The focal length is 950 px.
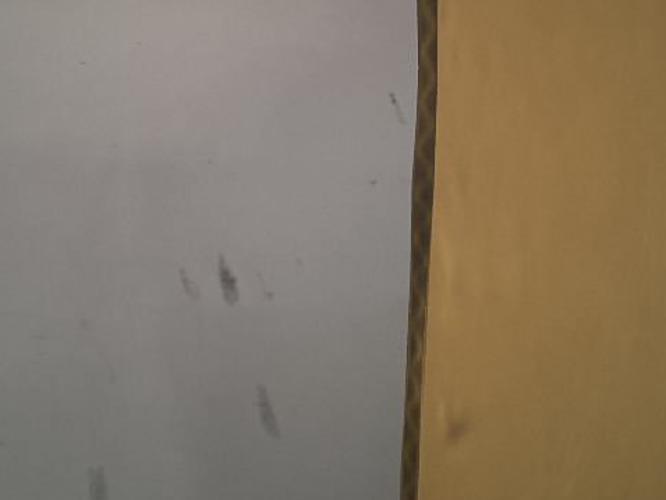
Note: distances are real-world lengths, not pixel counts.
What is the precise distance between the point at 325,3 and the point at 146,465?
179mm

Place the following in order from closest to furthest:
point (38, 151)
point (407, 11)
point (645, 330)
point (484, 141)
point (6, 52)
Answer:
point (484, 141), point (645, 330), point (38, 151), point (6, 52), point (407, 11)

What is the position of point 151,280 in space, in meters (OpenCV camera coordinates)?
(-0.044, 0.007, 0.228)

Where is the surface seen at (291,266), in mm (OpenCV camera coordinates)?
(-10, 4, 240)

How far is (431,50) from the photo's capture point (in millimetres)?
65

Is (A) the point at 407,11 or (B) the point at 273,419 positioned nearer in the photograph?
(B) the point at 273,419

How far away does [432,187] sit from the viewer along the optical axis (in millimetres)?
66

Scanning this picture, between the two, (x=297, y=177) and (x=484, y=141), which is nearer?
(x=484, y=141)

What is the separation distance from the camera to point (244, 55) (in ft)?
0.954

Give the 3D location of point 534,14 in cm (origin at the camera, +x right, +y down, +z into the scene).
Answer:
(1.5, -1.8, 7.1)

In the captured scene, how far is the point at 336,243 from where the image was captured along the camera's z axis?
0.248 m

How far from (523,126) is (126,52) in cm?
22.7

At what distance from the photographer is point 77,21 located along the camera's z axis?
285mm

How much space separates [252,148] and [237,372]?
0.244ft

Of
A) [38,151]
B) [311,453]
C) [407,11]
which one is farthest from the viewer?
[407,11]

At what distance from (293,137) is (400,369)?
81mm

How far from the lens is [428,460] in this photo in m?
0.071

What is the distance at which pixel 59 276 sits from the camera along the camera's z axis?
223mm

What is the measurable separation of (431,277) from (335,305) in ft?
0.549

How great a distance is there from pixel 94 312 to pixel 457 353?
6.33 inches

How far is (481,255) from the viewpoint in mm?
71

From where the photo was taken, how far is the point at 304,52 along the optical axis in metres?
0.298

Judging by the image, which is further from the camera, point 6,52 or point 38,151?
point 6,52
